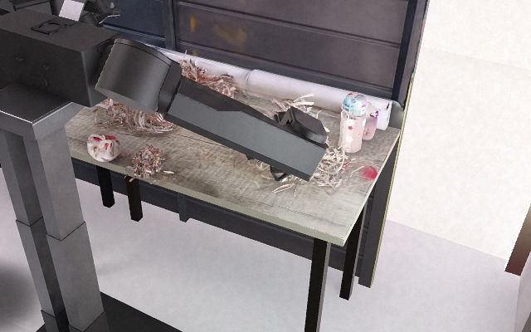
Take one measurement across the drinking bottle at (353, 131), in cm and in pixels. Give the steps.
Actual span ≈ 6.8 cm
Edges: (340, 130), (362, 133)
Apparent span = sqrt((362 - 340)^2 + (133 - 130)^2) = 22 px
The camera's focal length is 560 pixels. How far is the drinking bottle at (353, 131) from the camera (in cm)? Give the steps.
Depth = focal length * actual span / apparent span = 560 * 6.8 / 22 = 173.1 cm
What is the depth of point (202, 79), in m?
2.00
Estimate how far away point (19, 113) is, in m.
1.06
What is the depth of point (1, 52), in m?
1.13
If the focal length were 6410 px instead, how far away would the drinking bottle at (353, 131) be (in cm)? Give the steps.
Depth = focal length * actual span / apparent span = 6410 * 6.8 / 22 = 1981.3 cm
